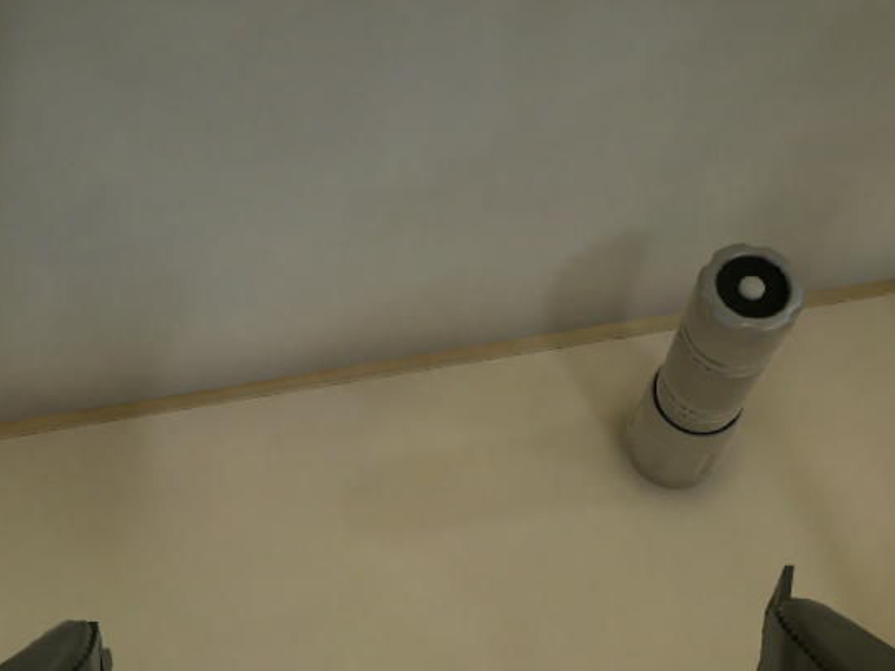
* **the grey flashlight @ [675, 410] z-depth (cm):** 33.2
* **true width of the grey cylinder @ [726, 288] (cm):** 2.7
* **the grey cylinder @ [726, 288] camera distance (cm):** 28.6
